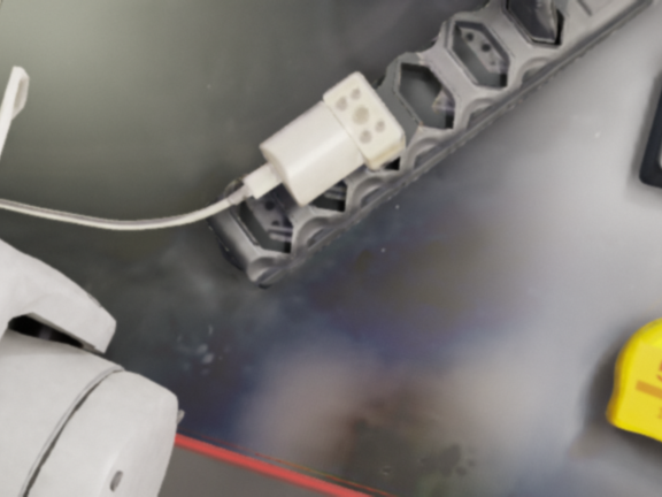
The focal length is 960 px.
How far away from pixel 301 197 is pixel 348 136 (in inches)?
1.37

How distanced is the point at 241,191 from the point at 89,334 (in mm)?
174

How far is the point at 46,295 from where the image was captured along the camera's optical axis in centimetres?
24.5

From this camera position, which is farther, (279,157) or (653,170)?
(653,170)

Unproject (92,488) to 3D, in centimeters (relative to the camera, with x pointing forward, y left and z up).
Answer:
(24.3, 6.1, -6.1)

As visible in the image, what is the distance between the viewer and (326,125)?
0.431m

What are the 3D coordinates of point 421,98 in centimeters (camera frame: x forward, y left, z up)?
(47.5, -4.5, 7.5)

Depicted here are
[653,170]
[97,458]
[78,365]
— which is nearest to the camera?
[97,458]

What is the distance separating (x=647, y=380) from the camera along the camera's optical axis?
44.0 centimetres

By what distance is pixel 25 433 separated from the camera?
24.8 centimetres

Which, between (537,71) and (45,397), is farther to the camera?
(537,71)

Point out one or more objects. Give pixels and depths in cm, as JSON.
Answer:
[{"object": "white plug adapter", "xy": [305, 158], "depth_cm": 43.1}]

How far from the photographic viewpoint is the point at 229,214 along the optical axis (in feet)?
1.531

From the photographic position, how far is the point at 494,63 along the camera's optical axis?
18.67 inches

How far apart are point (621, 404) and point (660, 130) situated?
13.4 cm

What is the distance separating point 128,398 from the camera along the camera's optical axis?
0.263 metres

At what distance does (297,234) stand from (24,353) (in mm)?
211

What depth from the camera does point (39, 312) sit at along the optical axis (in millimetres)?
247
